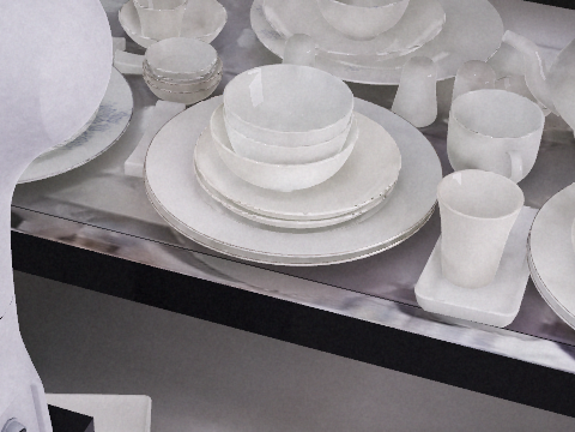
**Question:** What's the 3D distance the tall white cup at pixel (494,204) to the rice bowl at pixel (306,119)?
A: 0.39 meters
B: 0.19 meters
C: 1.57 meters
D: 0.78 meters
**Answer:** B

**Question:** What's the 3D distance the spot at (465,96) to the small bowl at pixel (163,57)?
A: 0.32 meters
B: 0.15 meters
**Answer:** A

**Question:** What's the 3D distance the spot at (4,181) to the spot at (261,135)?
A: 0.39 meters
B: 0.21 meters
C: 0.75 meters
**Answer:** A

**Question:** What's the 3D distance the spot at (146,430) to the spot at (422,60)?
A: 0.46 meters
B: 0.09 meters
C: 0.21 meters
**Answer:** A

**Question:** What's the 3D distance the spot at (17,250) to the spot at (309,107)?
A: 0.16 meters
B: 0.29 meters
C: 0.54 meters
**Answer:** B

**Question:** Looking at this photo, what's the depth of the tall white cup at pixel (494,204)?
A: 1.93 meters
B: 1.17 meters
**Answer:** B

